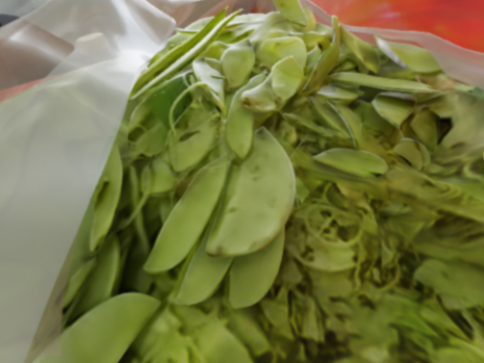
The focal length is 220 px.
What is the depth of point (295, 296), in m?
0.106
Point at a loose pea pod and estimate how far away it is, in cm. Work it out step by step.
Location: (169, 239)
Edge pixels: (159, 270), (225, 154)
Apparent span = √((225 - 159)² + (270 - 154)²) = 133 px
True span ≈ 6.2 cm
Distance from the camera = focal length · true span / apparent span = 220 · 6.2 / 133 = 10.3 cm
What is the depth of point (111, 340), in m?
0.088
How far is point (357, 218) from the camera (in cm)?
11.2
